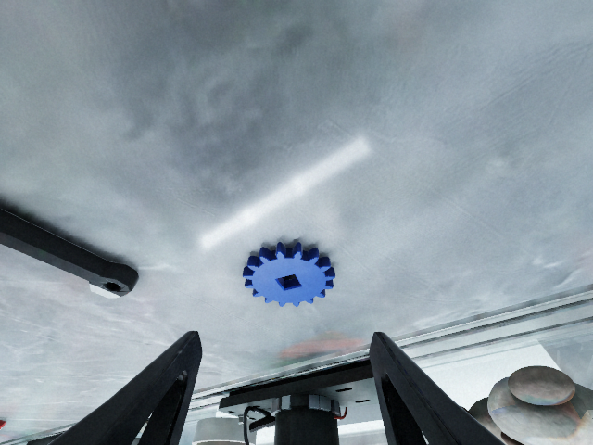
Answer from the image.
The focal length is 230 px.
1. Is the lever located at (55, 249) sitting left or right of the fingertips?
left
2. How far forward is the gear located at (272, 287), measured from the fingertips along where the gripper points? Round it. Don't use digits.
four centimetres
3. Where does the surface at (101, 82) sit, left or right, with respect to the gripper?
left
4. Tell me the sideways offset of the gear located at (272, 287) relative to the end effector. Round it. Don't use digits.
one centimetre to the left
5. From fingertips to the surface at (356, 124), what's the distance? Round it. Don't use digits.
nine centimetres
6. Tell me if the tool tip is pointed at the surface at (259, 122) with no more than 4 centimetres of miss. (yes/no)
no
